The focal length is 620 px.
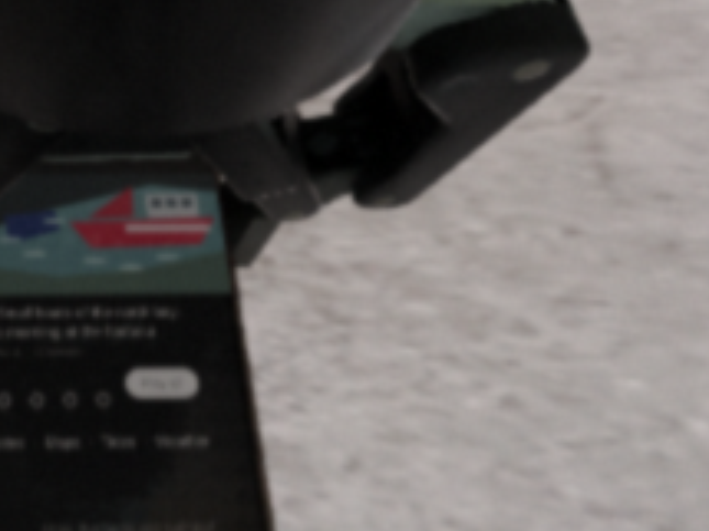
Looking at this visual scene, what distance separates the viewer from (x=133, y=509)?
14.0 centimetres

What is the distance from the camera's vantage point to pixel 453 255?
319mm

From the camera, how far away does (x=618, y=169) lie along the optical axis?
0.375 m

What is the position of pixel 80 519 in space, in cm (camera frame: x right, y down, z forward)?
(-6.1, 5.8, 13.5)

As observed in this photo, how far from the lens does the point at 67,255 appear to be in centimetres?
15.8

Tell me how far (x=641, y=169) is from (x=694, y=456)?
13.5 cm

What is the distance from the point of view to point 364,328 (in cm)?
28.6

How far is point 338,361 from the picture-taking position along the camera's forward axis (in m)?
0.275

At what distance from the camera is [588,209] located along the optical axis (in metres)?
0.357

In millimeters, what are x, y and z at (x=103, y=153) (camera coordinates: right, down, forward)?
(-46, -20, 109)

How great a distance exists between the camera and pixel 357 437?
26.4 cm

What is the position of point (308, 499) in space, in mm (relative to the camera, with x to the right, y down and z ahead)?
(-23, 82, 247)

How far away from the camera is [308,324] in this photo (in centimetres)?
27.7

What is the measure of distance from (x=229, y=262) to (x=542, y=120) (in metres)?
0.245
